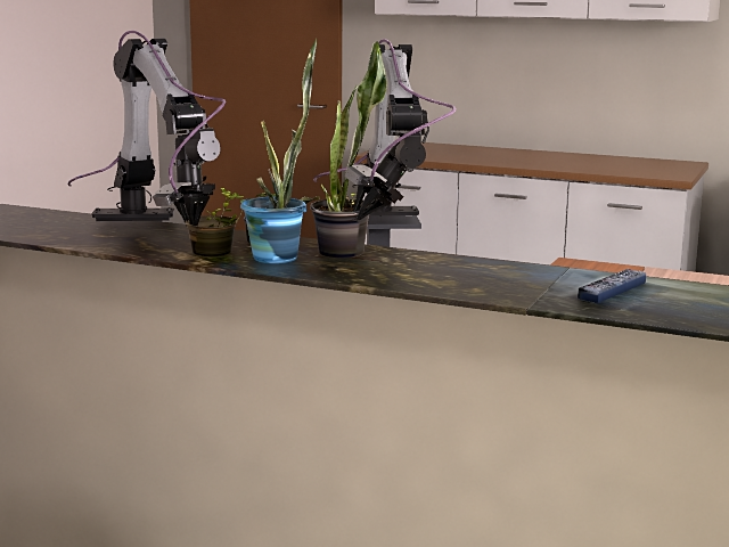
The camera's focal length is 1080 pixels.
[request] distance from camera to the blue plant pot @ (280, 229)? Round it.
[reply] roughly 2.3 m
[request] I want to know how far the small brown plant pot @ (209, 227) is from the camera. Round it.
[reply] roughly 2.4 m
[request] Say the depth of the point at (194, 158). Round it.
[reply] roughly 2.4 m
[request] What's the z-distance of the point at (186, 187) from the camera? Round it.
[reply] roughly 2.4 m
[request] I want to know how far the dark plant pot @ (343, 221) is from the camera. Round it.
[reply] roughly 2.4 m
